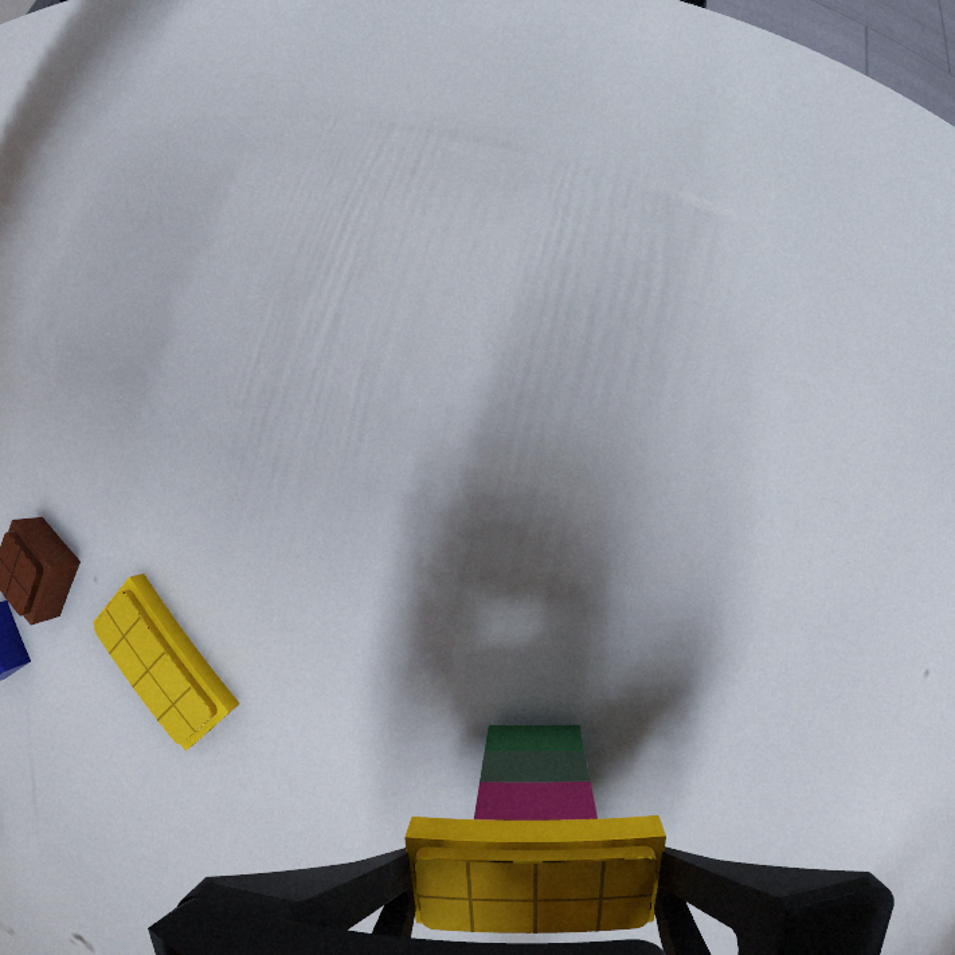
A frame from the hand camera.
### What side-to-side motion aligns the claw with the brown square brick at pixel column 42, row 588?
Left: 19.6 centimeters.

### How far away along the pointing direction is the brown square brick at pixel column 42, row 588 from the gripper fingertips?
3.2 centimeters.

### I'm the arm. In my wrist camera, how far is the brown square brick at pixel column 42, row 588 above or below where I'm pointing?
Up: 6.7 centimeters.

